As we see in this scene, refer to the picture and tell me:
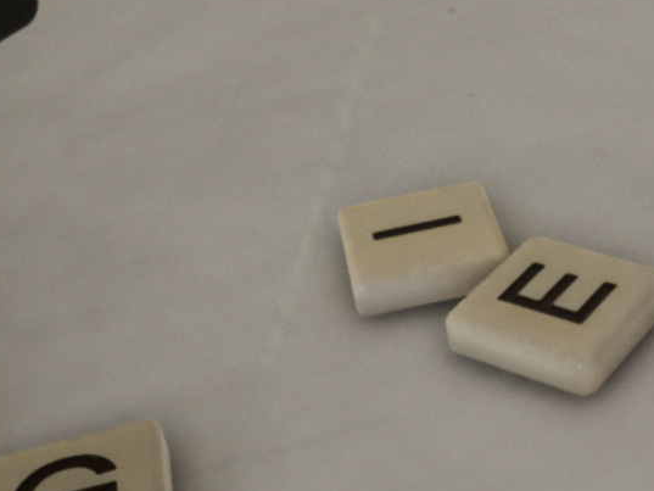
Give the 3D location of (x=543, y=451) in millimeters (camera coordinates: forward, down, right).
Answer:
(127, 21, 22)

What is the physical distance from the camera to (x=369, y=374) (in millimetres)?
143

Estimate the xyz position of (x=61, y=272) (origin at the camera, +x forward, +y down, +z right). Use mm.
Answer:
(174, 4, -35)

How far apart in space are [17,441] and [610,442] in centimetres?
6.6

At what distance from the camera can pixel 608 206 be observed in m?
0.16

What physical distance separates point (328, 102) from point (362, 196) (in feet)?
0.10

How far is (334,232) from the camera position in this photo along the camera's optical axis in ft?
0.56

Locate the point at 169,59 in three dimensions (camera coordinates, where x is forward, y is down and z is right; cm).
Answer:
(22.7, -3.2, -2.7)

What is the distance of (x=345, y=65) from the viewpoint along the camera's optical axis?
0.21m

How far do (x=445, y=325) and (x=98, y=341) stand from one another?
0.04 m

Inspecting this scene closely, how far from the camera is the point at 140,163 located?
0.642 ft

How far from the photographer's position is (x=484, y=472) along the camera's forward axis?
0.414 ft

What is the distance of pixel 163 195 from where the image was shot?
0.611ft

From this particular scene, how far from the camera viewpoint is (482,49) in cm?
20.9

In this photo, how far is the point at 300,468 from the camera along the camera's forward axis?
13.2 centimetres

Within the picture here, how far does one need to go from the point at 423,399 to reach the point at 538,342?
1.4cm
